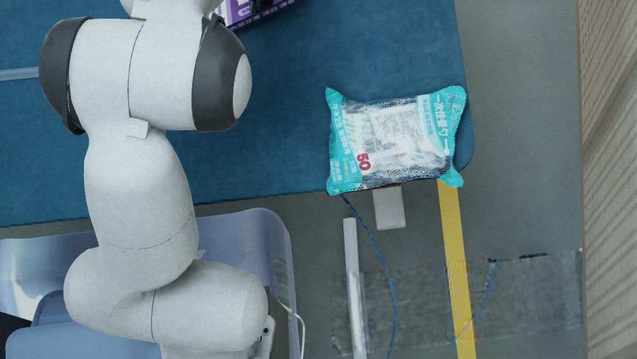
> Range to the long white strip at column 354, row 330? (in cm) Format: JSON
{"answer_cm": 221.7}
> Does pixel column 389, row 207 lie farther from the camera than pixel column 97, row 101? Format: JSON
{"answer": true}
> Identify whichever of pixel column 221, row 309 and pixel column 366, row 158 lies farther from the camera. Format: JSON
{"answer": "pixel column 366, row 158"}
